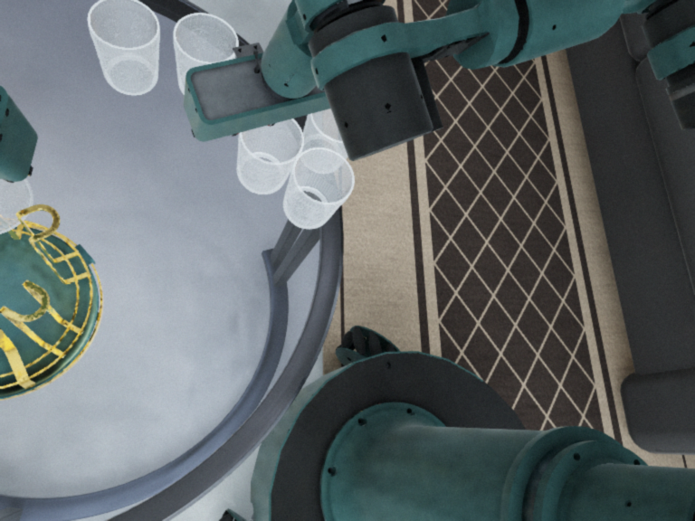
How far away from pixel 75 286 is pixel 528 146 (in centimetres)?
131.5

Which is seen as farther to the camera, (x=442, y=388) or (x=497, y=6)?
(x=442, y=388)

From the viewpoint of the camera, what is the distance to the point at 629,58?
1.345m

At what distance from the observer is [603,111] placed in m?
1.410

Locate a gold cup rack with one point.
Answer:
(46,307)

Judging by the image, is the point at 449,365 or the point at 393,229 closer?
the point at 449,365

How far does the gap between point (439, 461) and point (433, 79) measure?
1207 millimetres

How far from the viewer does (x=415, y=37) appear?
276mm

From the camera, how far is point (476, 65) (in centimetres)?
32.1

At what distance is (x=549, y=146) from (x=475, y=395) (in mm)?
966

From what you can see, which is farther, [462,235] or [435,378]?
[462,235]

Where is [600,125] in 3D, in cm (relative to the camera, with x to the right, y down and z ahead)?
(73.9, -39.5, 141.6)

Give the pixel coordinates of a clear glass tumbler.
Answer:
[129,46]

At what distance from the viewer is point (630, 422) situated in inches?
47.84

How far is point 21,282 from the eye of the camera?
0.538m

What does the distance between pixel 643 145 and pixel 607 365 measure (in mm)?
590

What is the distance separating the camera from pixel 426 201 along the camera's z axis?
1.290m

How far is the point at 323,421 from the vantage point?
764 mm

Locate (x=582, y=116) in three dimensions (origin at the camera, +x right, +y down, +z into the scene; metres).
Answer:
(0.721, -0.443, 1.488)
